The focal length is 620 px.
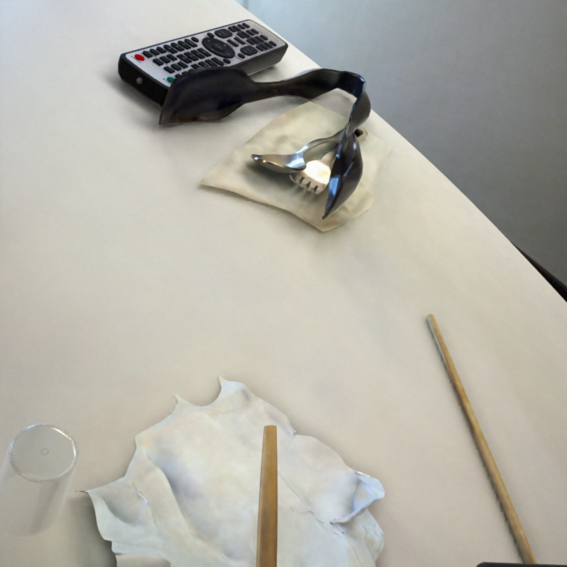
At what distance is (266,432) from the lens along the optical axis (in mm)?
158

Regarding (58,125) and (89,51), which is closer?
(58,125)

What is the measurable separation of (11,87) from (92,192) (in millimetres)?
105

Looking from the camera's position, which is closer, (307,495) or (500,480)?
(307,495)

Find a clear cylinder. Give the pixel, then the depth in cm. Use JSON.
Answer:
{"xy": [33, 469], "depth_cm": 19.5}

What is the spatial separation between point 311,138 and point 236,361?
27.4 cm

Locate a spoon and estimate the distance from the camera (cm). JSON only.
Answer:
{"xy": [290, 165], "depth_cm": 46.7}

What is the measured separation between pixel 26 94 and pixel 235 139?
0.15 meters

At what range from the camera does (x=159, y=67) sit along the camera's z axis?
0.46 m

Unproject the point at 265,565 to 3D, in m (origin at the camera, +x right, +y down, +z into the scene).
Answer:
(-0.004, 0.066, 0.146)

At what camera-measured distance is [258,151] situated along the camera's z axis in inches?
18.59

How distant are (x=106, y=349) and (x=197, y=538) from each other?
0.10 m

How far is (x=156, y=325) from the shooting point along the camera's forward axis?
309 millimetres

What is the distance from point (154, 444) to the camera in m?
0.26

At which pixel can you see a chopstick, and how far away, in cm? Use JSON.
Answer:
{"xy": [263, 544], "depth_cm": 14.8}

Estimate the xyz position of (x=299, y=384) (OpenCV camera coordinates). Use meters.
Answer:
(0.008, 0.052, 0.322)

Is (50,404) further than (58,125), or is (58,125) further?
(58,125)

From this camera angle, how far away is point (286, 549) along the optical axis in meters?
0.25

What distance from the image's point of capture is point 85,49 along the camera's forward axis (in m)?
0.48

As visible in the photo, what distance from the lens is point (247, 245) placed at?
1.270 ft
